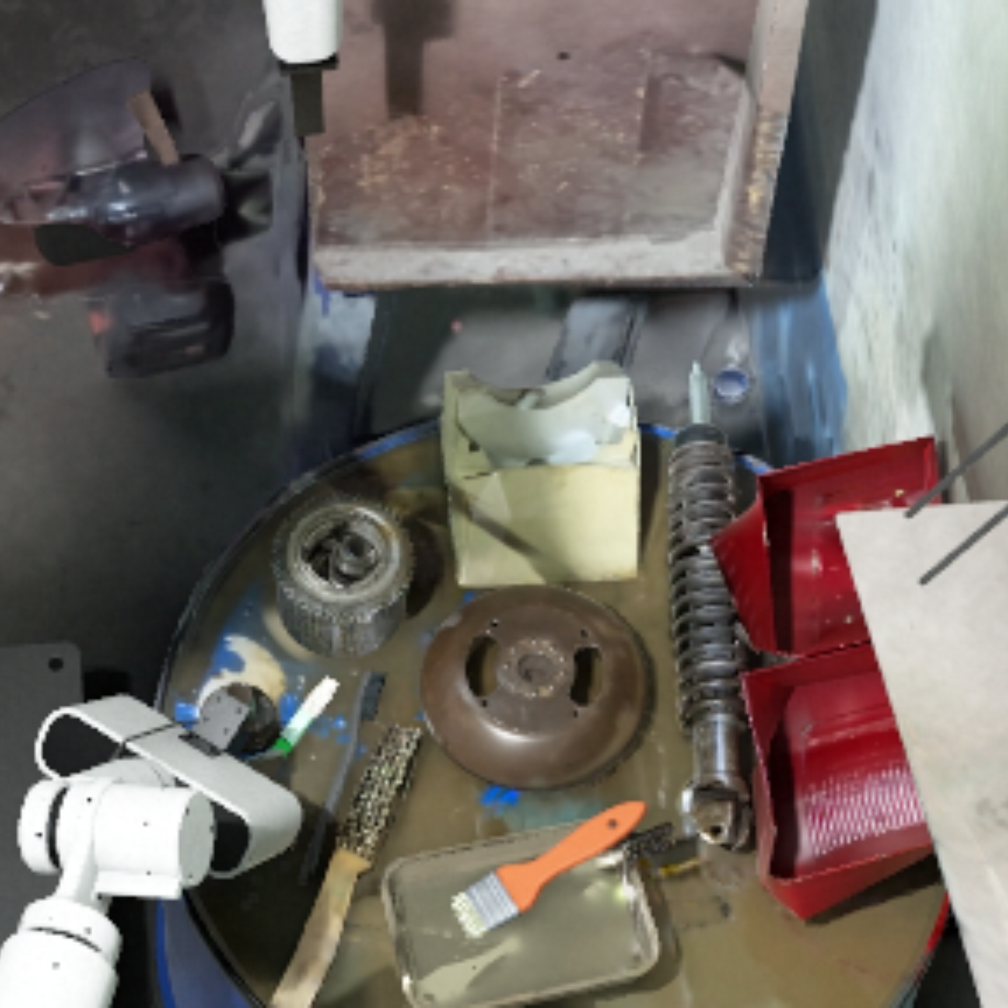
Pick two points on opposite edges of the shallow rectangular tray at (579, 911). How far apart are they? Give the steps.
Actual size ≈ 17.2 cm
Opposite edges: (395, 945), (643, 892)
Size in the image = √((643 − 395)² + (945 − 892)²) = 254 px
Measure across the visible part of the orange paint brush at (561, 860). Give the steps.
Actual size ≈ 14.7 cm
Opposite edges: (462, 920), (647, 809)
Size in the image = √((647 − 462)² + (920 − 809)²) = 216 px
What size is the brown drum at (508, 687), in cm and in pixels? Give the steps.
Actual size ≈ 16.0 cm
Opposite edges: (420, 687), (647, 687)
Size in the image = 647 − 420 = 227 px
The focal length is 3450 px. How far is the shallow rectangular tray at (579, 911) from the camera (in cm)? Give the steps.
Depth = focal length × actual size / size in the image = 3450 × 17.2 / 254 = 233.6 cm
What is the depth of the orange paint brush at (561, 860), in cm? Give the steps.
Depth = focal length × actual size / size in the image = 3450 × 14.7 / 216 = 234.8 cm
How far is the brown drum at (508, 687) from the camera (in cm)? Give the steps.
Depth = focal length × actual size / size in the image = 3450 × 16.0 / 227 = 243.2 cm
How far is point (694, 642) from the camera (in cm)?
245.2
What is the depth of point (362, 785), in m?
2.39
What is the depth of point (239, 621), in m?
2.49
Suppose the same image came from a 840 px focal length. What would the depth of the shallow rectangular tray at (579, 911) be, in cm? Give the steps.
Depth = focal length × actual size / size in the image = 840 × 17.2 / 254 = 56.9 cm
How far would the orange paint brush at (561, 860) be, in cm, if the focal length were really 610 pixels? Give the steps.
Depth = focal length × actual size / size in the image = 610 × 14.7 / 216 = 41.5 cm
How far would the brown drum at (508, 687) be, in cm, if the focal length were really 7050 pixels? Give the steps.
Depth = focal length × actual size / size in the image = 7050 × 16.0 / 227 = 496.9 cm
